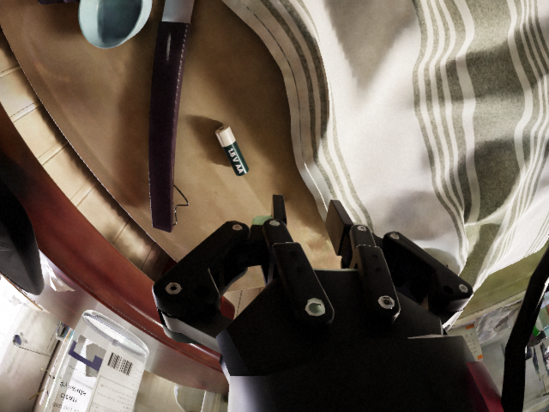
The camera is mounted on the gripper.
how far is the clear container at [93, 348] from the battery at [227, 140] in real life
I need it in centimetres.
21.0 cm
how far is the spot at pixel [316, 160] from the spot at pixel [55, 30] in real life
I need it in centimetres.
31.8 cm
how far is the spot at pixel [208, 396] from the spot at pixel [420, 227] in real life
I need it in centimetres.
48.5 cm
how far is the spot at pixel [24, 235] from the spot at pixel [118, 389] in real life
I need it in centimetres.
14.8 cm
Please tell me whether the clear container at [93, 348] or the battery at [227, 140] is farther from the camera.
the battery
